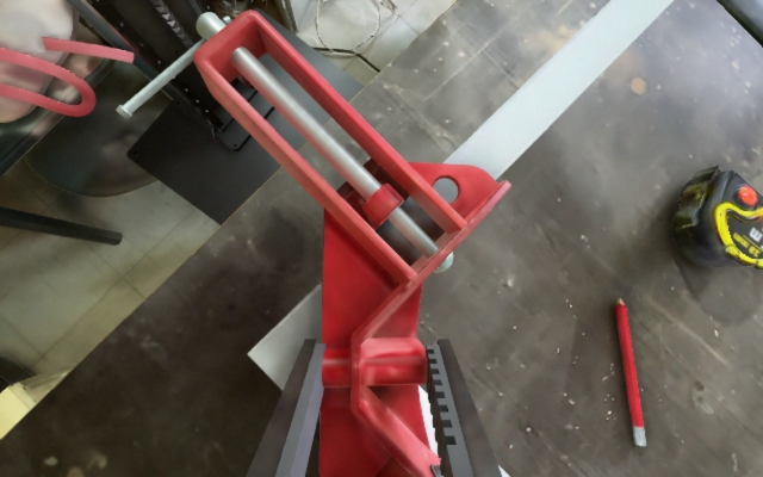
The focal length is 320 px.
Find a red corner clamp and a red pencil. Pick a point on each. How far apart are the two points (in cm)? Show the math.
Red corner clamp: at (380, 435), depth ≈ 8.8 cm
Red pencil: at (627, 349), depth ≈ 23.9 cm
Offset across the image ≈ 18.7 cm
Depth offset = 23.9 − 8.8 = 15.1 cm
Total distance = √(offset across the image² + depth offset²) = √(18.7² + 15.1²) = 24.0 cm
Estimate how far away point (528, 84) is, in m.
0.122
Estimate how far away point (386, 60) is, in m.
1.192
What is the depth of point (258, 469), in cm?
6.1
